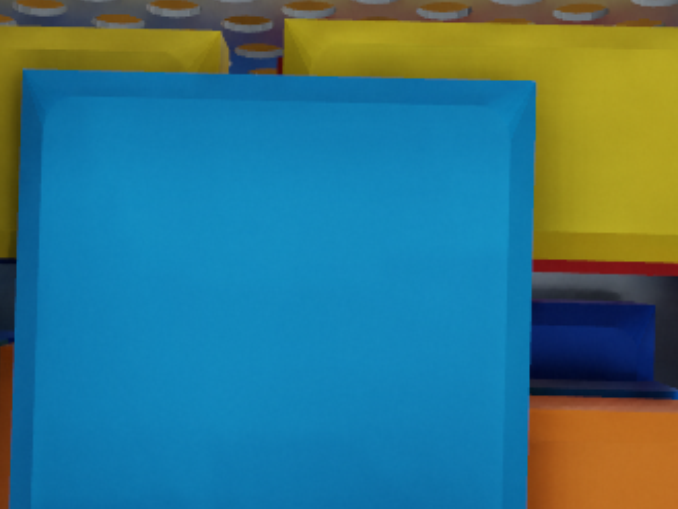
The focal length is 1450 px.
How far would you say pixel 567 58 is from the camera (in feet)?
0.630

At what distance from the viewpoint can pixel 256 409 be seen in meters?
0.178

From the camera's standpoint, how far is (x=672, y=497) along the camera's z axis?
0.631 feet

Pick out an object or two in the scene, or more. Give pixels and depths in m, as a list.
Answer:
- light blue rectangular block [256,281]: 0.178 m

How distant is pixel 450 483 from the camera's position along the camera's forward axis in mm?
178

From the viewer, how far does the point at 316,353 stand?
17.8 cm

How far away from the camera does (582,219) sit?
192 millimetres

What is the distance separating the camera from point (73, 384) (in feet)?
0.582

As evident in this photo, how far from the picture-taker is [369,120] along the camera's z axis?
0.178 metres
